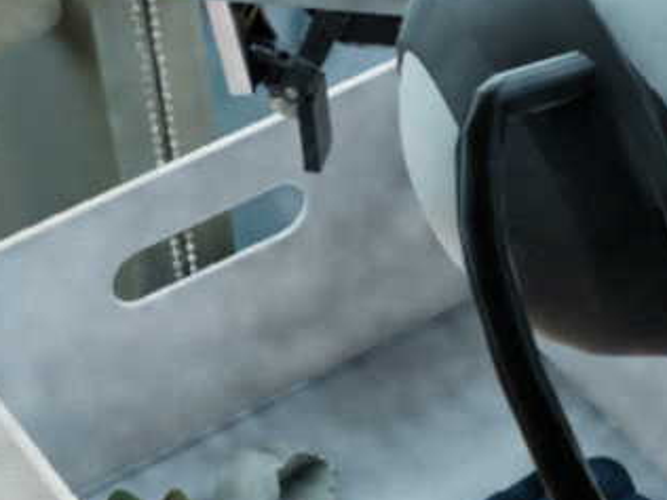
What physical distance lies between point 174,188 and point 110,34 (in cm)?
10.8

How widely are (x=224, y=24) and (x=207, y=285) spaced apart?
0.210 meters

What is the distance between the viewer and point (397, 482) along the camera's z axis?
5.249ft

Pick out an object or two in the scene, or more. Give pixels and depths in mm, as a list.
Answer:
- small crumpled cloth (292,496): 1575 mm

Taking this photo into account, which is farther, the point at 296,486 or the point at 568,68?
the point at 296,486

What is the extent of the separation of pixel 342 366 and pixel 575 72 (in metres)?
0.873

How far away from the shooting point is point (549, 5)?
0.803 meters

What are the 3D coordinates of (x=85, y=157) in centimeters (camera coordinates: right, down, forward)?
(-11.9, -4.5, 168.9)

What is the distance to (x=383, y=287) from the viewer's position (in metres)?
1.644

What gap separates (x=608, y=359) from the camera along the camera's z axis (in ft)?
5.206

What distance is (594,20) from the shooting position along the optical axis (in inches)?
31.42

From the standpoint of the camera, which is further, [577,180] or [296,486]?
[296,486]

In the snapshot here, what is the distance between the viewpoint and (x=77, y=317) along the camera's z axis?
5.093 ft

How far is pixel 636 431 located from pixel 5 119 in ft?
1.197

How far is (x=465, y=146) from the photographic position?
0.772 metres

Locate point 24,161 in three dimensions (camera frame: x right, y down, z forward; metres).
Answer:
(-0.154, -0.044, 1.749)

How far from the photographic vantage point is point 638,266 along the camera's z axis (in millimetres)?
797
